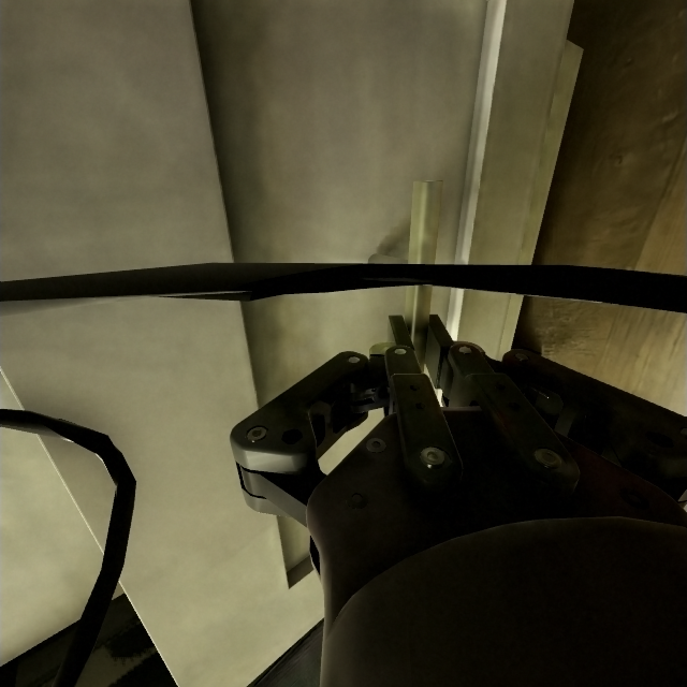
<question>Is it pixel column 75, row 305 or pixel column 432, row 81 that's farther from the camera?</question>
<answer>Looks like pixel column 432, row 81.</answer>
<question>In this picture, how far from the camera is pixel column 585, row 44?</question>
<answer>Approximately 47.6 centimeters.</answer>
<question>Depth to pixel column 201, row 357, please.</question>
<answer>It's roughly 12.0 centimeters from the lens.</answer>
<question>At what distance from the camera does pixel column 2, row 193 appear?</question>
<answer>Maybe 7.7 centimeters.</answer>
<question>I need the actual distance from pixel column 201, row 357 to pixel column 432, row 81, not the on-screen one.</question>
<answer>~16.7 centimeters</answer>
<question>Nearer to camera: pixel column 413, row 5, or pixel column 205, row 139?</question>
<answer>That would be pixel column 205, row 139.</answer>
